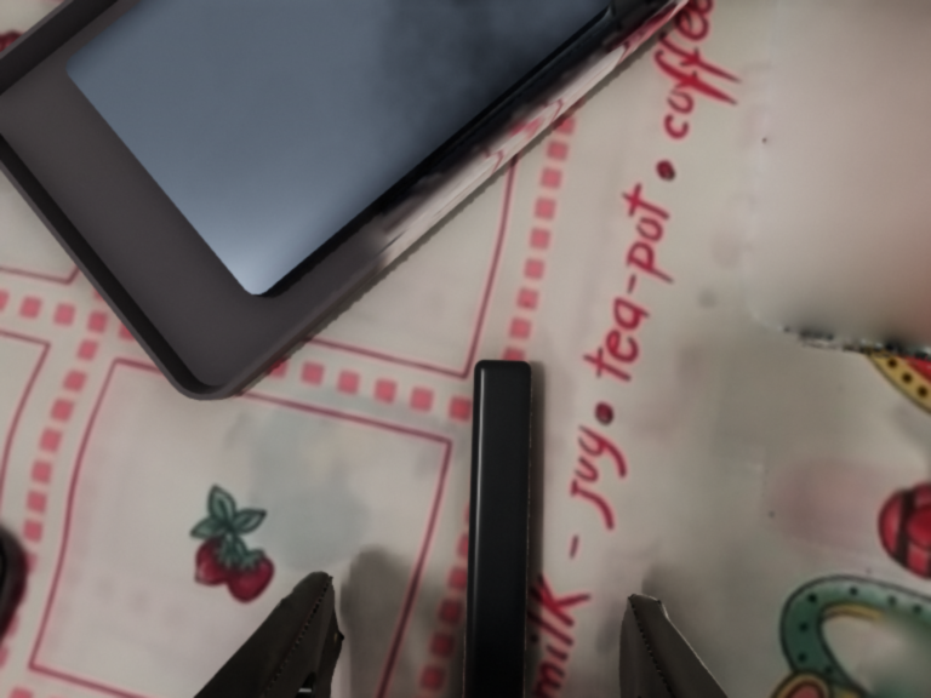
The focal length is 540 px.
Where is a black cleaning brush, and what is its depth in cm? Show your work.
Pixel: (506, 492)
Opposite edges: (469, 528), (528, 529)
Apparent size = √((528 − 469)² + (529 − 528)²) = 59 px
Actual size ≈ 1.1 cm
Distance from the camera = focal length × actual size ÷ apparent size = 540 × 1.1 ÷ 59 = 10.1 cm
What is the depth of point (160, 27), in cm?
11.3
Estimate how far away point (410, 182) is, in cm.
11.2
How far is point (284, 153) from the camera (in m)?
0.109
